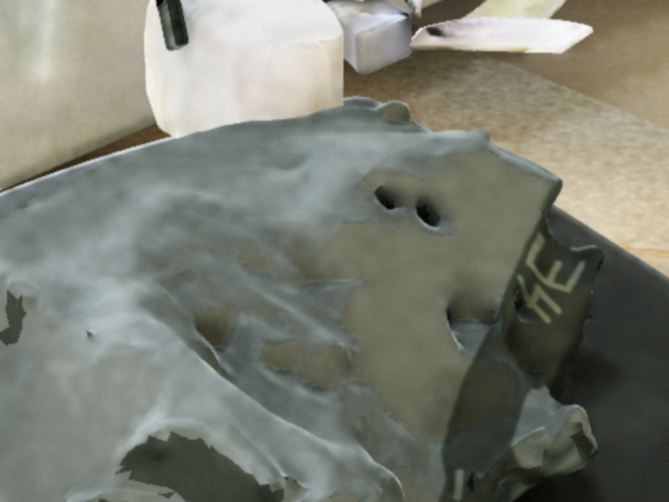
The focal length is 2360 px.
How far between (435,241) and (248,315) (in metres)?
0.087

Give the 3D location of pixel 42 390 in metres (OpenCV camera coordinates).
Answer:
(-0.103, 0.049, 0.834)

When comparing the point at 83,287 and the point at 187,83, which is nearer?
the point at 83,287

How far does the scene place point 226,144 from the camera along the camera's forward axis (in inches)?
38.06

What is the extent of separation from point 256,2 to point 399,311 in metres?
0.269

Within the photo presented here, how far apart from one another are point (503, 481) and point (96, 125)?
1.139 metres

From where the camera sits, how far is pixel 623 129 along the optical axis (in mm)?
2245

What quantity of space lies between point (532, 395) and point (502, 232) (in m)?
0.073

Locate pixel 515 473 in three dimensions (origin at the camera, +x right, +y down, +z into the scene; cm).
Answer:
(6.7, 8.2, 87.3)

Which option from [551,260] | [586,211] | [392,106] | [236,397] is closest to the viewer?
[236,397]

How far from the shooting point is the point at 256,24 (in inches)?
42.77

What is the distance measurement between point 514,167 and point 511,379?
0.096m

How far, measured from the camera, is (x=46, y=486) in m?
0.816

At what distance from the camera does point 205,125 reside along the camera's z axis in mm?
1111

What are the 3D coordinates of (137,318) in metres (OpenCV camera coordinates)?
(-0.069, 0.024, 0.828)

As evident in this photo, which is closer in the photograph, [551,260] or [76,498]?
[76,498]

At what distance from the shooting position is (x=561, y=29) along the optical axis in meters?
1.114

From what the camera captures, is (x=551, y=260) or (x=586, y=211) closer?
(x=551, y=260)

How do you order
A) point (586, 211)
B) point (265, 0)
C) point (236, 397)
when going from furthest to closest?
1. point (586, 211)
2. point (265, 0)
3. point (236, 397)

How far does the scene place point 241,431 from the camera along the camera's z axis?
0.779m

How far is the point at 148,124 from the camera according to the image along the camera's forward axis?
201.6 cm

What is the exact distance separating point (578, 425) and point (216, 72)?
30.4 centimetres

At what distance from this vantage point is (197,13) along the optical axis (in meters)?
1.110
